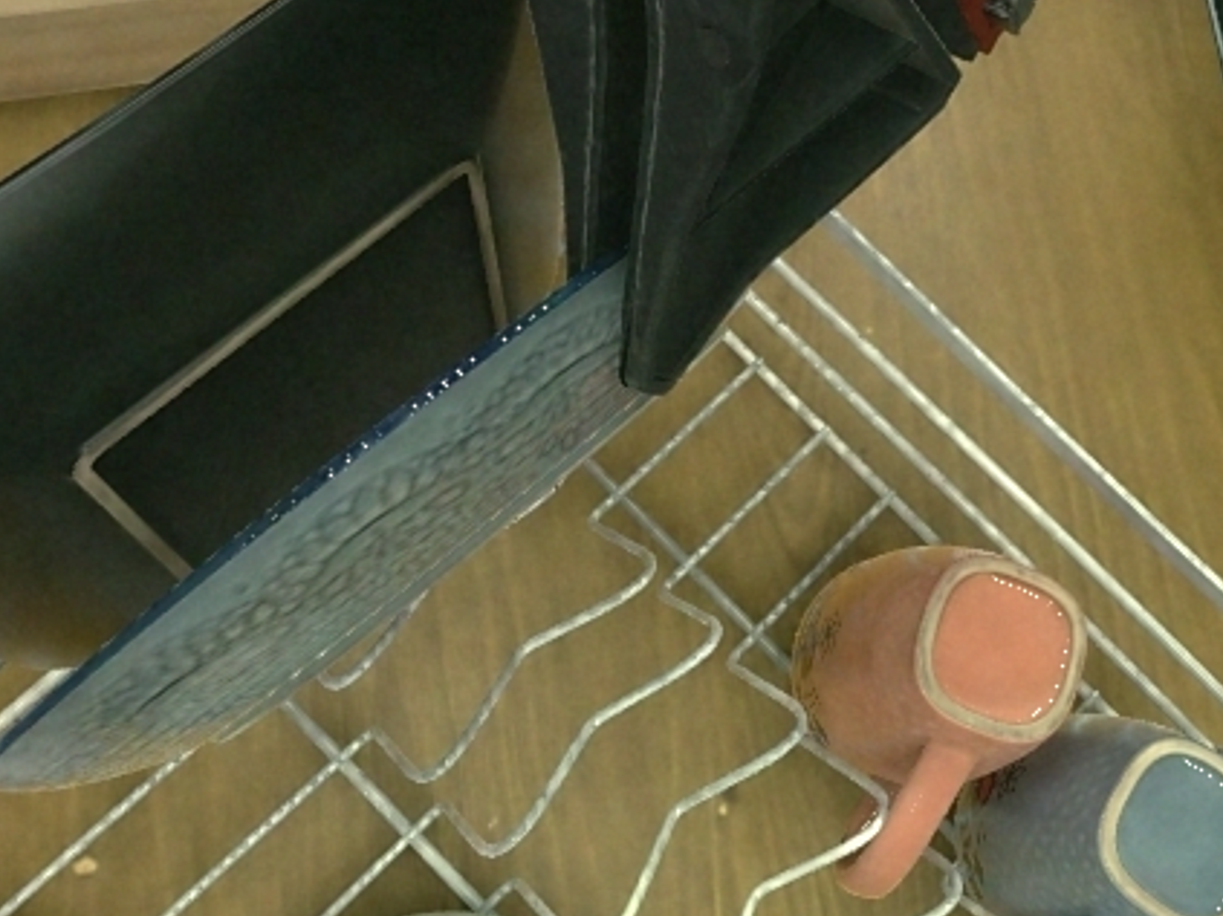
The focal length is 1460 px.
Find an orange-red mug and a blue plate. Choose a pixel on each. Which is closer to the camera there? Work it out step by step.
Orange-red mug: at (903, 712), depth ≈ 36.8 cm
Blue plate: at (307, 567), depth ≈ 23.4 cm
Comparison: 23.4 < 36.8
Closer: blue plate
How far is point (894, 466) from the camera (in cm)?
49.8
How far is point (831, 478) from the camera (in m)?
0.49
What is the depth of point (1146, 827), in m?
0.36
